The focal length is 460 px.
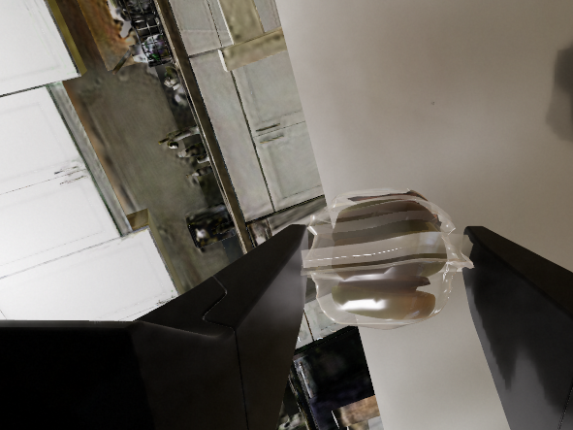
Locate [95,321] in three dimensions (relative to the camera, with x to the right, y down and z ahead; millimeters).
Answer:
(-16, 9, 42)

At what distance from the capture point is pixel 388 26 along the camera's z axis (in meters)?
0.244

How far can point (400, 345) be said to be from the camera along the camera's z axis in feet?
1.408

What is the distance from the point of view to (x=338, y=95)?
1.172ft

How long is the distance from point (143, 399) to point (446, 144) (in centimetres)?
21.3

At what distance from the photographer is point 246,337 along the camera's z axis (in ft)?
0.223

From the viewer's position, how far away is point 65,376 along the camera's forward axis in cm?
4.3

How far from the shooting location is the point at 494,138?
0.186m

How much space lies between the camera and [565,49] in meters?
0.137

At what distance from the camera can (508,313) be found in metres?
0.080

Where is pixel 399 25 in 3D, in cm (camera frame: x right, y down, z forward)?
(5.9, -9.7, 23.2)

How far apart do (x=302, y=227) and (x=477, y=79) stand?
0.125 metres

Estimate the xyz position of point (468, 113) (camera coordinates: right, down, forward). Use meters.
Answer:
(0.083, -0.046, 0.199)

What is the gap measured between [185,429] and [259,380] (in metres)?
0.025

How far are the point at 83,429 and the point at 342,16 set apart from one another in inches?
11.74

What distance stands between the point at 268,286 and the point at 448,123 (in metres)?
0.173

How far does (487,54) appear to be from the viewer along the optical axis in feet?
0.571
